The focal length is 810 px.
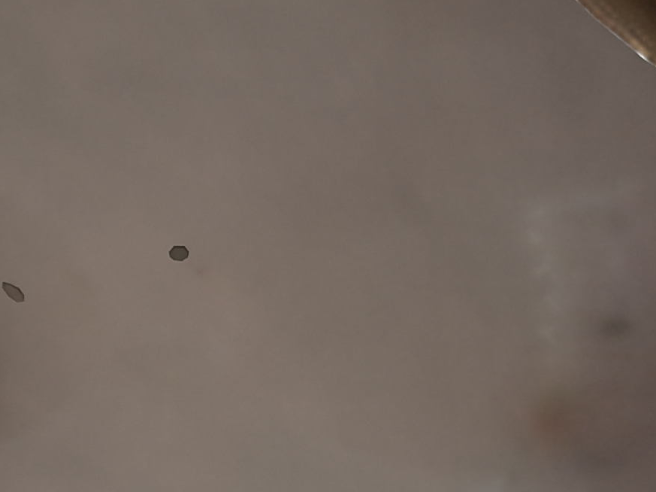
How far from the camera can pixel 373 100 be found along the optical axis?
8.20 inches

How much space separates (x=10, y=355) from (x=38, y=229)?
5.3cm

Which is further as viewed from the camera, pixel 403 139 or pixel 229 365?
pixel 229 365

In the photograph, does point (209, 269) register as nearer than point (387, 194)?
No

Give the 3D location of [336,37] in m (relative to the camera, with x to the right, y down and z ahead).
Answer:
(0.002, -0.052, 0.202)

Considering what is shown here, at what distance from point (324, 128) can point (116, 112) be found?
57mm

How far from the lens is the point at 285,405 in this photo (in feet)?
0.867

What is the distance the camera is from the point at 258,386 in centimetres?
26.2

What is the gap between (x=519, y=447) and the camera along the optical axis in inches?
10.14

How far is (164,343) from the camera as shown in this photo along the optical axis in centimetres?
26.0

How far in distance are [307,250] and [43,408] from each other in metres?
0.118

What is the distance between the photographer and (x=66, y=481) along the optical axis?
299 mm

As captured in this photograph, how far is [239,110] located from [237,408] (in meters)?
0.104

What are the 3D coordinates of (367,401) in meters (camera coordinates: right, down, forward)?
(0.012, 0.049, 0.258)

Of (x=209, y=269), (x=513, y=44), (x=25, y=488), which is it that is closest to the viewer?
(x=513, y=44)

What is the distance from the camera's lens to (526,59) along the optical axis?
0.197 meters

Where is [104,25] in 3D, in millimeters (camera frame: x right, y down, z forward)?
(-58, -57, 210)

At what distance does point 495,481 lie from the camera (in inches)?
10.48

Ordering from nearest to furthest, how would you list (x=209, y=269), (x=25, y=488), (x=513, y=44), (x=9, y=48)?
(x=513, y=44)
(x=9, y=48)
(x=209, y=269)
(x=25, y=488)

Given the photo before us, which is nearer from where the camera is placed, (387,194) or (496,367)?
(387,194)

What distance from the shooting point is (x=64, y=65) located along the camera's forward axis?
21.8 cm

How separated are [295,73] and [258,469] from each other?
0.142 m

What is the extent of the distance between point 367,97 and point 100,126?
75mm
